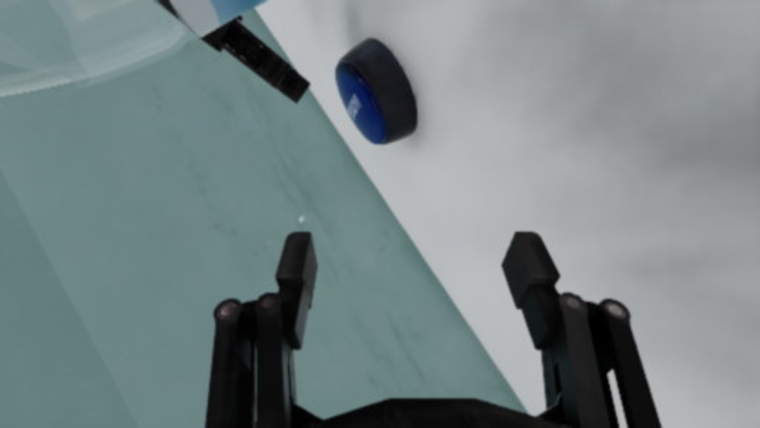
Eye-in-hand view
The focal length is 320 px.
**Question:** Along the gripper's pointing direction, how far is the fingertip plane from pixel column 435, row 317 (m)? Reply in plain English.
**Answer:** 0.18 metres or so.

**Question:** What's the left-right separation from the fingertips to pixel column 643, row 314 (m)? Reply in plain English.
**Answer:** Roughly 0.13 metres to the right.

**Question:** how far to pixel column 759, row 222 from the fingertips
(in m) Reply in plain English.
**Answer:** My estimate: 0.12 metres.

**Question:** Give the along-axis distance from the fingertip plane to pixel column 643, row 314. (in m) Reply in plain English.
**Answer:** 0.02 metres ahead.

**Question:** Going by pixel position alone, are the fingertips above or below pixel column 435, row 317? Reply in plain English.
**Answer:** In the image, the fingertips are above pixel column 435, row 317.

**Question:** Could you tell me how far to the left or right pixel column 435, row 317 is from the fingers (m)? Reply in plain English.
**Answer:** Should be 0.07 metres to the right.

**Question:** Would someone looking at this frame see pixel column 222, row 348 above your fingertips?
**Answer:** No.

